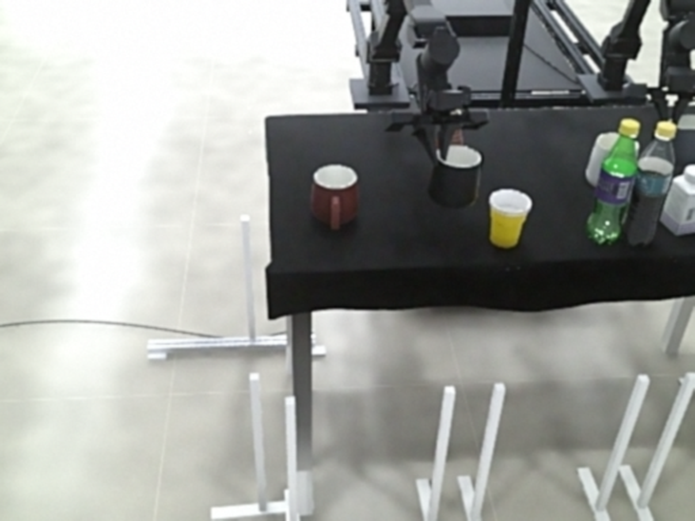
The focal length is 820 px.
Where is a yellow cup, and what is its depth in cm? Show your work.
Location: (517, 200)
Endpoints: (490, 202), (530, 202)
Size in pixels = 530 - 490 = 40 px
Actual size ≈ 7.3 cm
Distance = focal length × actual size / size in pixels = 820 × 7.3 / 40 = 149.7 cm
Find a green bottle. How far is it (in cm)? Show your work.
Location: (611, 190)
Endpoints: (600, 244), (631, 119)
Size in pixels = √((631 - 600)² + (244 - 119)²) = 129 px
Actual size ≈ 24.3 cm
Distance = focal length × actual size / size in pixels = 820 × 24.3 / 129 = 154.5 cm
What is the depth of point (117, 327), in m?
2.440
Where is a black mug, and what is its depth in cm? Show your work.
Location: (448, 177)
Endpoints: (430, 173), (479, 181)
Size in pixels = √((479 - 430)² + (181 - 173)²) = 50 px
Actual size ≈ 9.0 cm
Distance = focal length × actual size / size in pixels = 820 × 9.0 / 50 = 147.6 cm
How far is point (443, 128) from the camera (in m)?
1.521
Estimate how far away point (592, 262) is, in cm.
151.9
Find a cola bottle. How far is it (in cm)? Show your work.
Location: (648, 197)
Endpoints: (634, 245), (667, 122)
Size in pixels = √((667 - 634)² + (245 - 122)²) = 127 px
Actual size ≈ 24.1 cm
Distance = focal length × actual size / size in pixels = 820 × 24.1 / 127 = 155.6 cm
